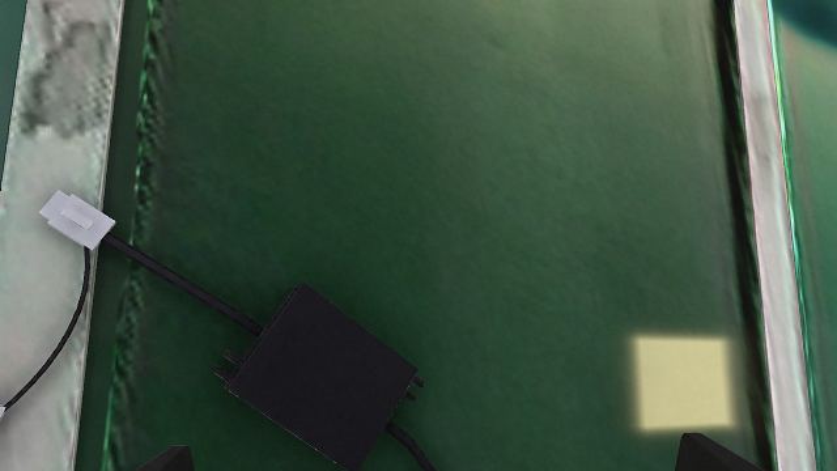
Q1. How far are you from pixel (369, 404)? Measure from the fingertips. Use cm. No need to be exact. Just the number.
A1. 19

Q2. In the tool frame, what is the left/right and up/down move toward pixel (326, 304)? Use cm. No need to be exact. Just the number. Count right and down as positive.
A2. (-5, 7)

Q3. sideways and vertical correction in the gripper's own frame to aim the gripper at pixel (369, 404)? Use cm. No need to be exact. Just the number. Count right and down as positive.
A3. (-3, 11)

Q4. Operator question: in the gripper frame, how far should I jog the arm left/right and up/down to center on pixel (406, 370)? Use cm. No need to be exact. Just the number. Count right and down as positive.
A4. (-1, 10)

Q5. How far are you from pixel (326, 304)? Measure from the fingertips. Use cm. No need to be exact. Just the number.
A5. 19

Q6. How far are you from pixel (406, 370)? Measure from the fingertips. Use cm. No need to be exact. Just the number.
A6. 20

